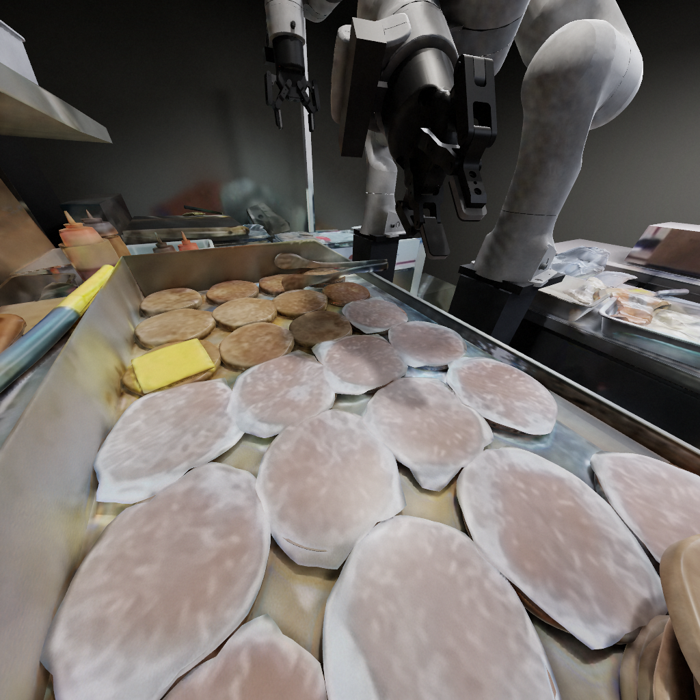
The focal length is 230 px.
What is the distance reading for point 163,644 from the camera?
117mm

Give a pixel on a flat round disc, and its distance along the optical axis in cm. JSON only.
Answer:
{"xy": [112, 644], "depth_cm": 11.7}

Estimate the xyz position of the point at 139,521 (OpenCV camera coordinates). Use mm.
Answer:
(-141, 116, 157)

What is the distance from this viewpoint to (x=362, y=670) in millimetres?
114

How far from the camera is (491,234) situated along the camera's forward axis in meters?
0.571

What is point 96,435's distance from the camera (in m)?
0.202

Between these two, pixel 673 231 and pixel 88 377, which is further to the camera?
pixel 673 231

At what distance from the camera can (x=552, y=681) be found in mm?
113

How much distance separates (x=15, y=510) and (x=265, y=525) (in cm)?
12.9

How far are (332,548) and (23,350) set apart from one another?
14.44 inches

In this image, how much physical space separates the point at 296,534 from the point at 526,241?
25.85 inches

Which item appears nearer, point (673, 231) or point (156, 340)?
point (156, 340)

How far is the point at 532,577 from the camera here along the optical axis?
143 mm

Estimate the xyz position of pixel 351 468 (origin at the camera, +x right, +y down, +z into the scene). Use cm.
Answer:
(0.1, 9.7, 19.1)

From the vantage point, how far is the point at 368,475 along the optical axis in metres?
0.187

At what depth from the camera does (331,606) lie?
0.428 ft

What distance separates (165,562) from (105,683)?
0.042 m

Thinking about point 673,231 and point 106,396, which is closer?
point 106,396
